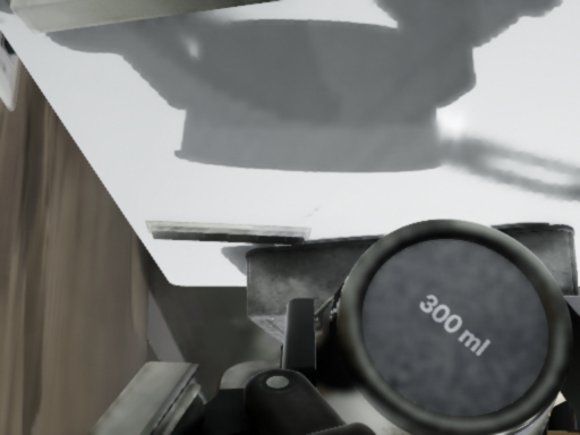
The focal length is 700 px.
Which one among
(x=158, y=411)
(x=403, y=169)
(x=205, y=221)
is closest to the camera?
(x=158, y=411)

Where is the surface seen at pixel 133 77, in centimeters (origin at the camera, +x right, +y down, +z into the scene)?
(-3.9, -3.5, 17.6)

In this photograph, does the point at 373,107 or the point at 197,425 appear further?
the point at 373,107

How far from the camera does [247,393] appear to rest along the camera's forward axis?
0.12 metres

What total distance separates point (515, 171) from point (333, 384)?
104 millimetres

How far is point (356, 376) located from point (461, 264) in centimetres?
3.5

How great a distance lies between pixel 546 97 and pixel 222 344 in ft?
4.24

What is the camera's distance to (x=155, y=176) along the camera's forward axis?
22.8cm

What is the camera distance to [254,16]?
15.3 centimetres

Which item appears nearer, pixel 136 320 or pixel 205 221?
pixel 205 221

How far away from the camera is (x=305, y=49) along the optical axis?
16.4 centimetres

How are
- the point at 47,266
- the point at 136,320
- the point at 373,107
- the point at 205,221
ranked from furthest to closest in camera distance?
the point at 136,320 → the point at 47,266 → the point at 205,221 → the point at 373,107

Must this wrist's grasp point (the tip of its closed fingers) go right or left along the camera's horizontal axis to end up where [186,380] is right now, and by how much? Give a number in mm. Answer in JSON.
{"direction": "left", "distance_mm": 53}

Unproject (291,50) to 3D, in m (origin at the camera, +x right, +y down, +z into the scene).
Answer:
(0.000, -0.039, 0.164)

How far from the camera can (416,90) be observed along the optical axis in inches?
7.05

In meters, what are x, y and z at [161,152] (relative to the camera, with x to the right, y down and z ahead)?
(-0.039, -0.020, 0.213)

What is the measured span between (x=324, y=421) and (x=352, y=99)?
0.319 feet

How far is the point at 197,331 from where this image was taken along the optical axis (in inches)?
56.44

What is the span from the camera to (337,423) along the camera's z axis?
0.362 feet

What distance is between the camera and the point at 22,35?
16.1cm

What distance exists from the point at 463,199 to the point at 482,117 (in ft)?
0.18

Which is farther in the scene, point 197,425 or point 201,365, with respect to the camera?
point 201,365

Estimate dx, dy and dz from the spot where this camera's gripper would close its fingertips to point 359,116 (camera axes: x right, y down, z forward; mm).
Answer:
(-16, -55, 19)

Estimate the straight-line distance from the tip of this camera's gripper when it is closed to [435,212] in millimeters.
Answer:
87

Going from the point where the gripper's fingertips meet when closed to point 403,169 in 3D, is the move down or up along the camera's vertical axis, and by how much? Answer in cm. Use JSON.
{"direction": "up", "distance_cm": 4.2}

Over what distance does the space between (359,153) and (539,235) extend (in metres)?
0.09

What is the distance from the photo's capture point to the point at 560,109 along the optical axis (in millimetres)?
187
